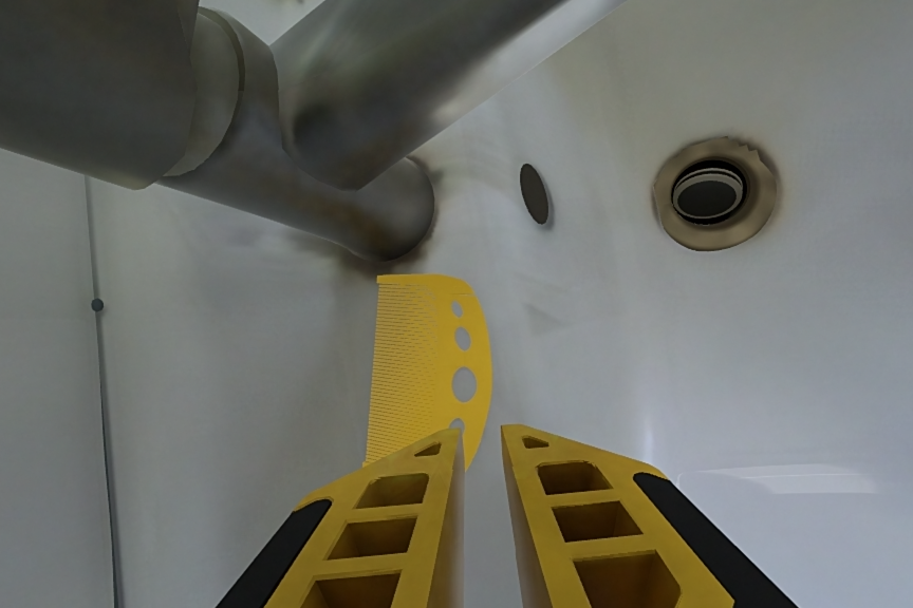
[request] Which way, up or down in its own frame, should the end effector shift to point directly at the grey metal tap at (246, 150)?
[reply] up
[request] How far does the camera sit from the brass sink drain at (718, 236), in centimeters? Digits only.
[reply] 23.1
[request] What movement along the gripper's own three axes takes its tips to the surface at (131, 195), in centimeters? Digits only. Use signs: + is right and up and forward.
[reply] (-12.0, 4.7, 7.9)
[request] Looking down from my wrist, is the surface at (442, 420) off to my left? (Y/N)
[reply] Y
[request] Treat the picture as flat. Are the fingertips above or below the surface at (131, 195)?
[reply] below
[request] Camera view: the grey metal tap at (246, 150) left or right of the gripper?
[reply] left
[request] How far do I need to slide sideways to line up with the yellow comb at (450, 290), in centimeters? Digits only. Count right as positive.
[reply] -0.9
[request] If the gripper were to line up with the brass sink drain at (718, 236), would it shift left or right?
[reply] right
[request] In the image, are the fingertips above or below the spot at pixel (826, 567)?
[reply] above
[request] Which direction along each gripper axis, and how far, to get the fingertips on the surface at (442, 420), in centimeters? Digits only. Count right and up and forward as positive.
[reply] (-1.4, -3.7, 4.6)
